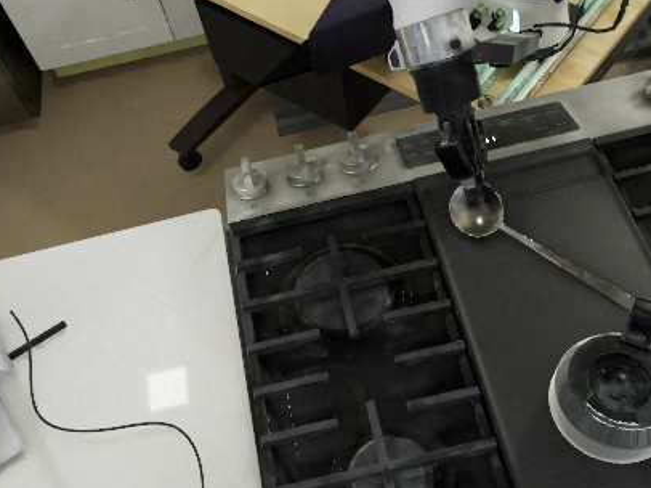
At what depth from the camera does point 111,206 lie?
2287mm

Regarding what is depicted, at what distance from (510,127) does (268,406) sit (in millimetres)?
522

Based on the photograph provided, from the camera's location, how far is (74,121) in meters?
2.517

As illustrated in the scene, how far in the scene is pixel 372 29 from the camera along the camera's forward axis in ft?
4.382

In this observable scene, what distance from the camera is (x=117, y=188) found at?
2.324 metres

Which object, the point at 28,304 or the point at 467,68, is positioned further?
the point at 28,304

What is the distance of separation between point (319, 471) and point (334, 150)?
47.3 cm

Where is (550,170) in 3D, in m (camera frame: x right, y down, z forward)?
(0.294, -0.095, 0.986)

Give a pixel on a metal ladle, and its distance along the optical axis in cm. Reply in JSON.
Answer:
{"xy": [489, 215], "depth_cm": 93.0}

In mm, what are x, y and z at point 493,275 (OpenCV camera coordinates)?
(201, 38, 904)

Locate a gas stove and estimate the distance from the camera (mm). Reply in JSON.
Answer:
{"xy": [350, 201], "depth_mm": 993}

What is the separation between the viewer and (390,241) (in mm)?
1011

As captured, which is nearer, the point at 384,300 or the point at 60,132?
the point at 384,300

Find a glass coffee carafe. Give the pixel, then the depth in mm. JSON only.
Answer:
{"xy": [595, 427], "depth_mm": 715}

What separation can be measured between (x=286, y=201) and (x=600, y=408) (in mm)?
479

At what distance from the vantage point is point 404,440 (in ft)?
2.743

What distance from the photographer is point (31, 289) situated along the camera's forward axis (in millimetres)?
1017

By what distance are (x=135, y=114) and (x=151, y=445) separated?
1806mm

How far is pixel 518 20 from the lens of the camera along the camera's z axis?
1.303m

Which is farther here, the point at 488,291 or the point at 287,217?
the point at 287,217
